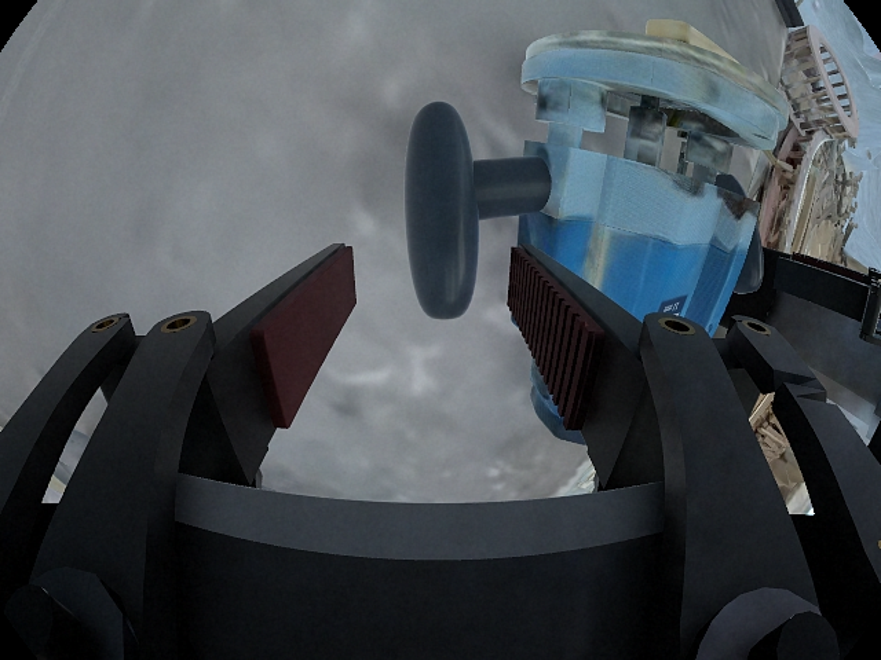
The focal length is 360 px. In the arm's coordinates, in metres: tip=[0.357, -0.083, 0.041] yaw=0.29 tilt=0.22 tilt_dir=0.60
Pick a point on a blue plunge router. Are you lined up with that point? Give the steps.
Blue plunge router: pixel (671, 228)
Where the gripper would land: (417, 258)
Gap right in the image ≈ 0.120 m
Gap up in the image ≈ 0.022 m
Image right, in the arm's axes = (cos(yaw), sin(yaw)) = (cos(0.29), sin(0.29)) = (0.958, 0.286)
Image up, in the arm's axes = (-sin(yaw), cos(yaw)) = (-0.286, 0.958)
Move = gap right * image right + gap up * image up = 0.120 * (0.958, 0.286) + 0.022 * (-0.286, 0.958) = (0.109, 0.055) m
Target = tip + move = (0.357, -0.083) + (0.109, 0.055) = (0.466, -0.028) m
Length of the move = sqrt(0.109^2 + 0.055^2) = 0.122 m
Lined up (within 0.02 m)? 0.122 >= 0.02, so no
